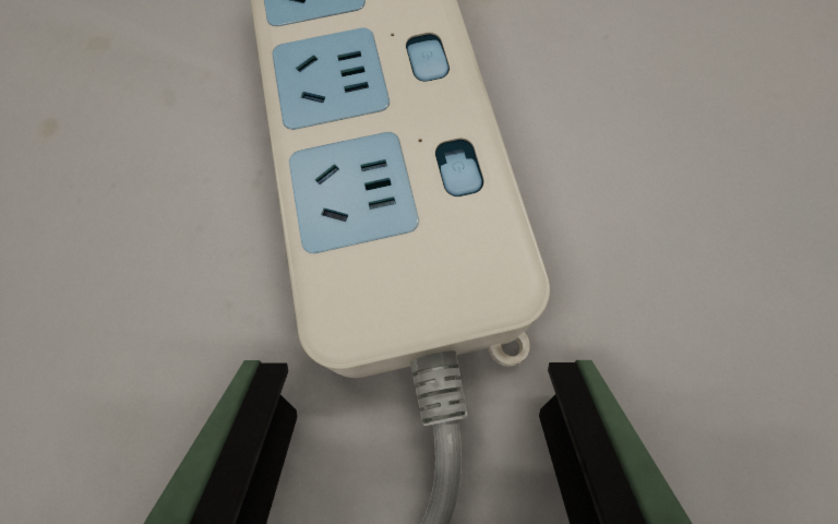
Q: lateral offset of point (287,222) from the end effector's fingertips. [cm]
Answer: left by 3.8 cm
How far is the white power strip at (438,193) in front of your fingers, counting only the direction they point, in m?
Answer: about 0.019 m
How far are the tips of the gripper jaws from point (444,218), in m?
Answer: about 0.045 m
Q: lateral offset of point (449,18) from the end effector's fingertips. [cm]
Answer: right by 1.0 cm
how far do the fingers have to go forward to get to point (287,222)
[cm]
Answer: about 1.4 cm
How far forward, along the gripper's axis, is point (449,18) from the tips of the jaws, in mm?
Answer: about 67 mm
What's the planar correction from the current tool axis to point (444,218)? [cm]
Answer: right by 0.8 cm and up by 4.3 cm
